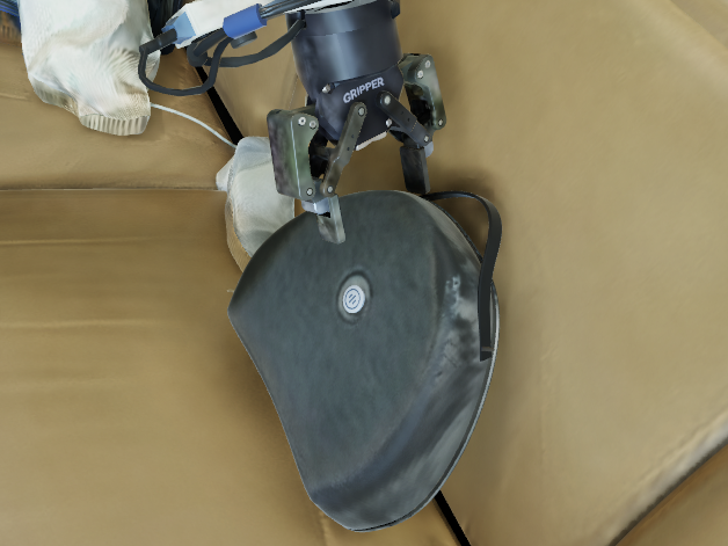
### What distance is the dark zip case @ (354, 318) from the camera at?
Around 60.6 cm.

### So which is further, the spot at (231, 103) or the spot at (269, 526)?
The spot at (231, 103).

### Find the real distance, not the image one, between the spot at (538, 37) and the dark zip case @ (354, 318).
Around 25.4 cm.

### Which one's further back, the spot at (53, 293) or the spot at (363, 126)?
The spot at (53, 293).

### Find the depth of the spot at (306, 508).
Around 67.2 cm.

